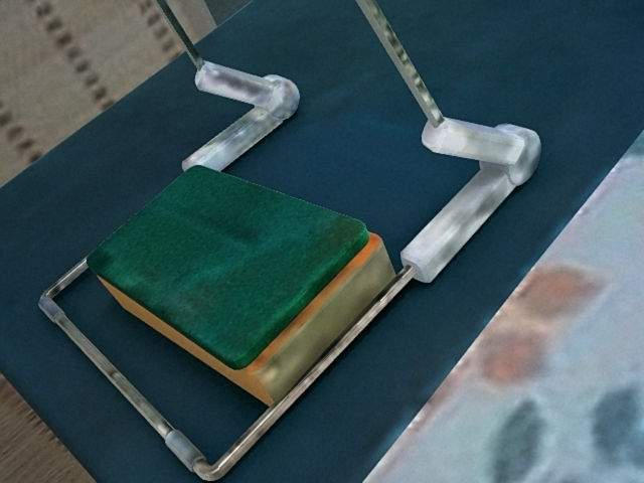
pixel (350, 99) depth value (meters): 0.341
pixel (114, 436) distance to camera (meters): 0.231
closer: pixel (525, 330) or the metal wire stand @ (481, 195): pixel (525, 330)
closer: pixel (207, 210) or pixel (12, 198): pixel (207, 210)
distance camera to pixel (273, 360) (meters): 0.200
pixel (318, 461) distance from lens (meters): 0.196
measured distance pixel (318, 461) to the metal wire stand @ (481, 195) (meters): 0.109
